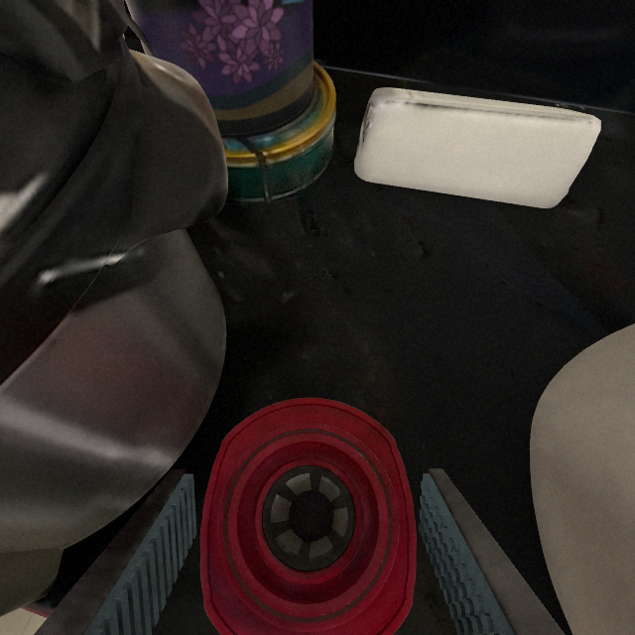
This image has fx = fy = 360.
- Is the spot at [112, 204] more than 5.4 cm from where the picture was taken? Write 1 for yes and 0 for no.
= 1
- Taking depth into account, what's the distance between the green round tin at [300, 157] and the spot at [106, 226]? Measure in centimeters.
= 25.8
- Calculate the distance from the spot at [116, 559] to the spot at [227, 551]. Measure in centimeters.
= 5.8
